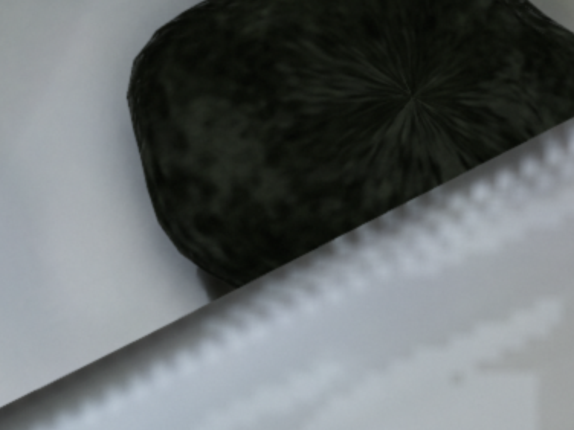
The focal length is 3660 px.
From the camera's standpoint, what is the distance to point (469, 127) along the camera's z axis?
44.0 cm

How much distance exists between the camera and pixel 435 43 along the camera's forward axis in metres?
0.446

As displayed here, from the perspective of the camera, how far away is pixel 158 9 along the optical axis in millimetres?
475

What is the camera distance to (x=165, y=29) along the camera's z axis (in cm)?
45.7

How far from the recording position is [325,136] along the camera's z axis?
17.37 inches

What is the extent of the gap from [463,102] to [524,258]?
0.218 m

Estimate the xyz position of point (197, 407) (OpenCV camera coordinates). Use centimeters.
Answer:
(-0.5, 1.2, 22.2)

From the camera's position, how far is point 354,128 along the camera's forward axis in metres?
0.441

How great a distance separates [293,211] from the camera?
439 mm

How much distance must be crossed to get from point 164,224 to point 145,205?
0.017m

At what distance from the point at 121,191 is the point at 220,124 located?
2.4 centimetres

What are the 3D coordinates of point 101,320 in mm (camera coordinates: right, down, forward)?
(-23, 13, 458)

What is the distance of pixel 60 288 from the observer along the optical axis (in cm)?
46.0

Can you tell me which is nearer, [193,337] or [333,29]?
[193,337]

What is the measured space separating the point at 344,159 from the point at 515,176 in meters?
0.213

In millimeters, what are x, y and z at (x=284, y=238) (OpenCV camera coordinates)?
(0, 3, 439)

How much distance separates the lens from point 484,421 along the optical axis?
8.68 inches

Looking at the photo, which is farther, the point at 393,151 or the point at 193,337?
the point at 393,151

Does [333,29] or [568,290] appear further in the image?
[333,29]

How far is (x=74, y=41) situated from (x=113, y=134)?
15mm
